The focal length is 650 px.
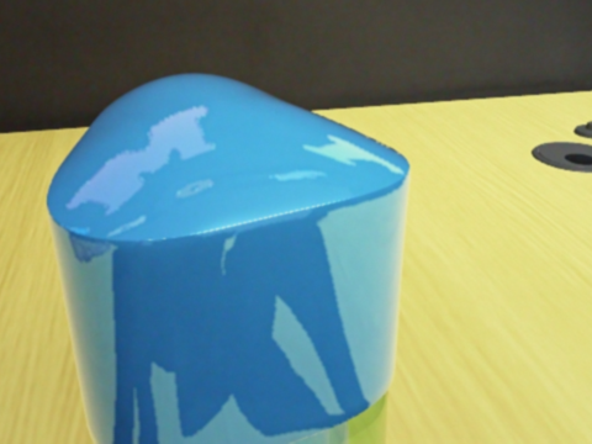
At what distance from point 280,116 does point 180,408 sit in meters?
0.031

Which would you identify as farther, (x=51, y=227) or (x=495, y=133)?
(x=495, y=133)

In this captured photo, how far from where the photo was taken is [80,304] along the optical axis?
6.1cm

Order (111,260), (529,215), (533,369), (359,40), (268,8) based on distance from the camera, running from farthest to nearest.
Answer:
(359,40), (268,8), (529,215), (533,369), (111,260)

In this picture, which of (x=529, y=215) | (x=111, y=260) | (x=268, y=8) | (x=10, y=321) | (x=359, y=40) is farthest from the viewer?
(x=359, y=40)

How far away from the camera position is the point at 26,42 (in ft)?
1.483

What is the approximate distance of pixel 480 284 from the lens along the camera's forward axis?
0.302 m

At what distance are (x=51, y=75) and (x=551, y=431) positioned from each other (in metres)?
0.408

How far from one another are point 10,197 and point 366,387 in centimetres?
36.7

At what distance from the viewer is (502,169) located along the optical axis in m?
0.429

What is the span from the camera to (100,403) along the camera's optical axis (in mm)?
66

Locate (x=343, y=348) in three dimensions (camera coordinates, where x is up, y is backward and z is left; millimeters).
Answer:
(-13, -68, -5)

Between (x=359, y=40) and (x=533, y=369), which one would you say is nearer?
(x=533, y=369)

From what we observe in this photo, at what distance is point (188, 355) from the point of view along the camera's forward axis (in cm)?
6.1

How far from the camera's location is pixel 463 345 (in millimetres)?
261

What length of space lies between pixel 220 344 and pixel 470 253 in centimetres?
28.4

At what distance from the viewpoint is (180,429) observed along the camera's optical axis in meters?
0.065

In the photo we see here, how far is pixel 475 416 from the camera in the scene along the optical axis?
0.226 m

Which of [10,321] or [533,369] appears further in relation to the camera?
[10,321]

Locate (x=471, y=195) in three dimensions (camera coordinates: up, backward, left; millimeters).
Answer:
(16, -392, -106)

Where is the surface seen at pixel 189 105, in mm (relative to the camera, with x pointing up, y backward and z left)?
(12, -70, 11)
